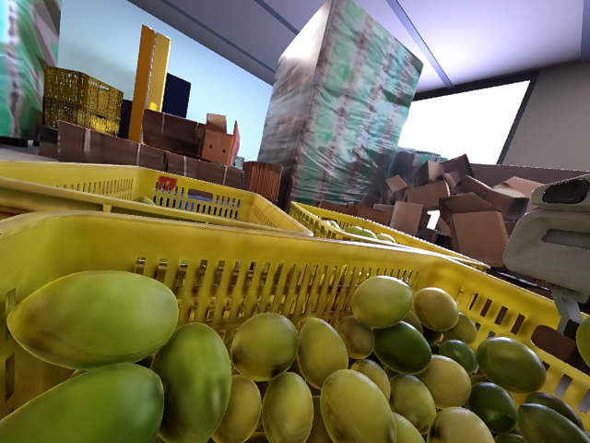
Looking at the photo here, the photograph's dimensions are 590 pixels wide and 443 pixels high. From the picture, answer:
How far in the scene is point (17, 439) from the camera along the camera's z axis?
78 millimetres

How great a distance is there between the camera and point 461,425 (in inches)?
6.47

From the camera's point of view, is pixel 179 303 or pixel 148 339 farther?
pixel 179 303

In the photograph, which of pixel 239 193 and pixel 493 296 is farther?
pixel 239 193

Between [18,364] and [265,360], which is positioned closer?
[18,364]

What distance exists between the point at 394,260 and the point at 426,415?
172 millimetres

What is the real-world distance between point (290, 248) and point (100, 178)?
41.0 cm

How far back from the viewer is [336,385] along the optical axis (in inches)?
6.39

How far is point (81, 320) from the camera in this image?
0.10m

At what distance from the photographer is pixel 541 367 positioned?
0.721ft

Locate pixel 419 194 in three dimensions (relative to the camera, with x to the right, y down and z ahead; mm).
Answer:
(943, -205, 1543)

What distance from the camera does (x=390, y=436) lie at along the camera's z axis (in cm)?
13.8

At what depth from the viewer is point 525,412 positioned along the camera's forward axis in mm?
182

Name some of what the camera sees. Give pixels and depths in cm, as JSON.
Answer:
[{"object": "big green lemon", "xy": [120, 326], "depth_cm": 11.3}]

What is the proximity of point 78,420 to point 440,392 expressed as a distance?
290 mm

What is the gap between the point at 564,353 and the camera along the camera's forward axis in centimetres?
59.0

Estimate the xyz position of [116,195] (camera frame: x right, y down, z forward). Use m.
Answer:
(-0.400, -0.059, 0.458)

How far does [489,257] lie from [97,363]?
1.35 meters
